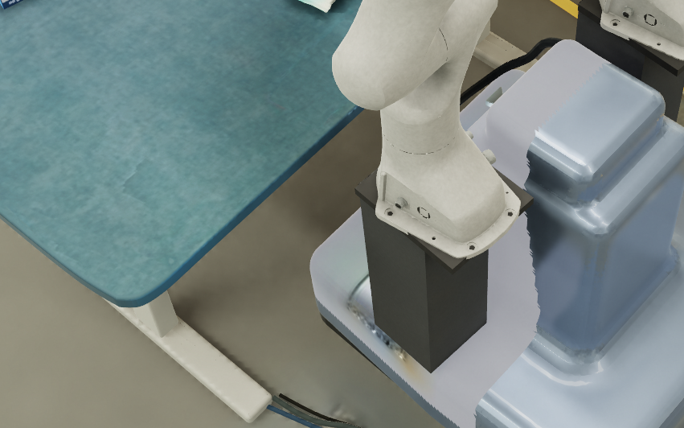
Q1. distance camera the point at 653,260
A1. 2.27 meters

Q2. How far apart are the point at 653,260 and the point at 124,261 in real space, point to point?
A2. 0.91 meters

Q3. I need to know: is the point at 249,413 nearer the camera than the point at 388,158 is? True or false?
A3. False

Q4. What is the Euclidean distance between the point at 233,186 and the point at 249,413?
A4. 0.72 meters

